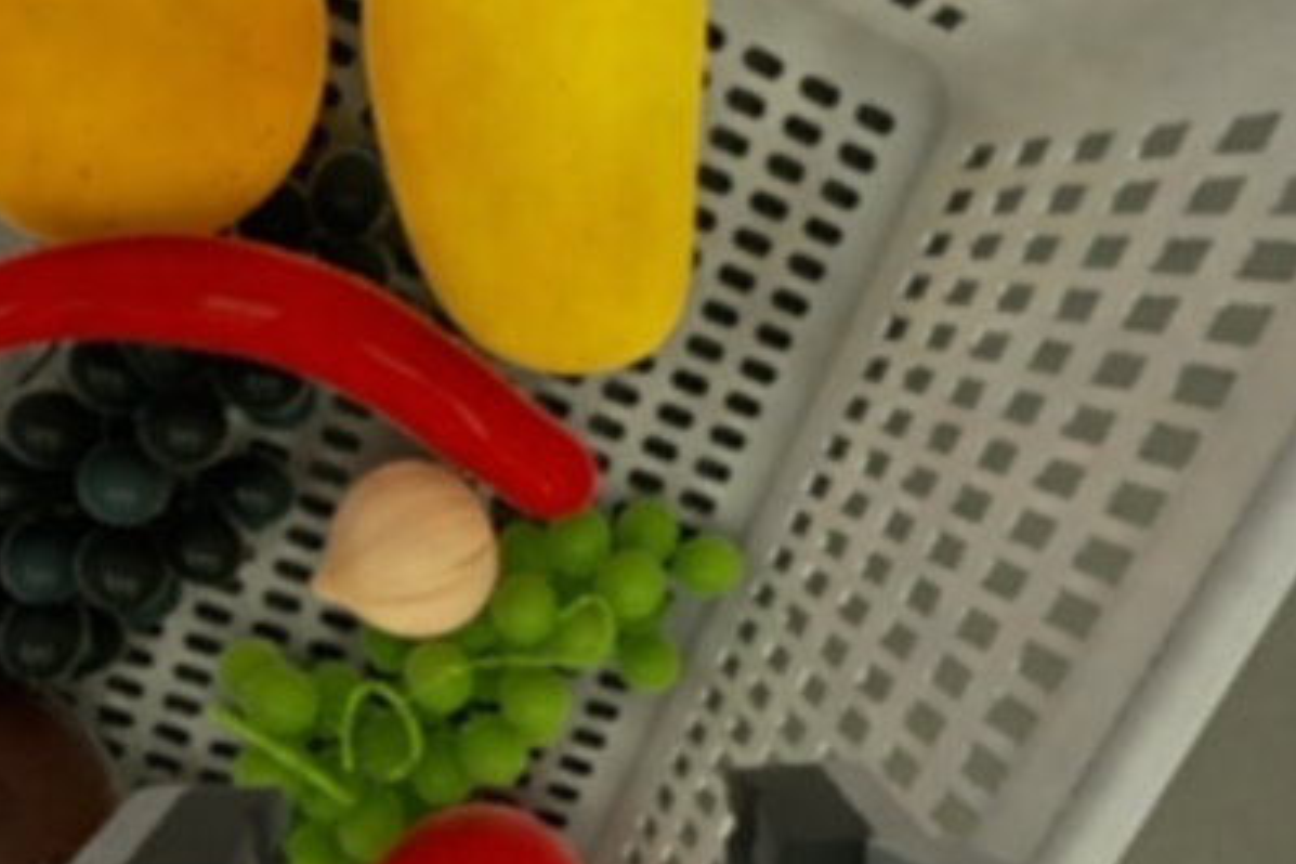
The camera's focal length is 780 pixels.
8.2 centimeters: is the fake onion at (433,531) wider than that? Return JSON.
Answer: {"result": false}
Give me the range from the camera to the orange fake fruit at (60,112). Use cm. Return JSON.
Answer: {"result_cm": 12.4}
From where this photo was taken, how far away is the green fake grapes at (332,836) in cm? Return JSON.
Answer: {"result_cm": 20.1}
